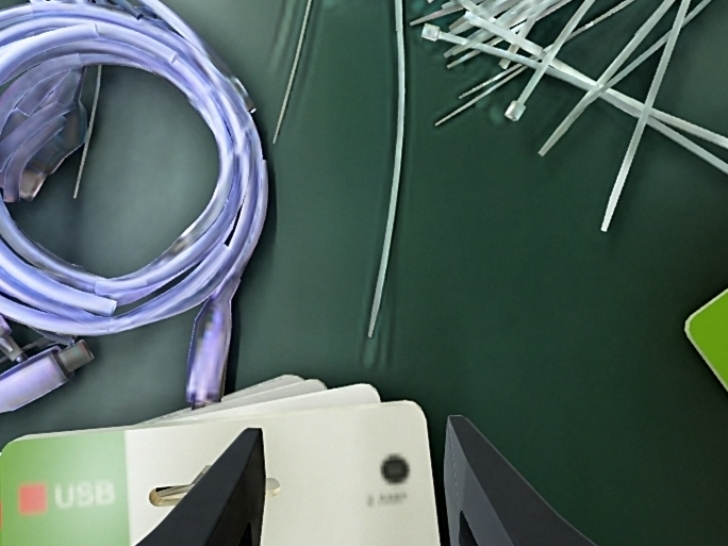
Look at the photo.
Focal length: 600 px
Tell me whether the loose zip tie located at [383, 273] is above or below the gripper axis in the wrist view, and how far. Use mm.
3 millimetres up
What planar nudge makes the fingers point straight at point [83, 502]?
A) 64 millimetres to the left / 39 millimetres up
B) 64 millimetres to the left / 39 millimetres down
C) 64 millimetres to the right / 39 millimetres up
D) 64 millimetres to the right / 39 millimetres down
B)
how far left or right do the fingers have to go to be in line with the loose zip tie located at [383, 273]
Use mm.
8 millimetres to the right
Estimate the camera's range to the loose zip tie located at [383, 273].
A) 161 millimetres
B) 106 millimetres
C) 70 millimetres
A)
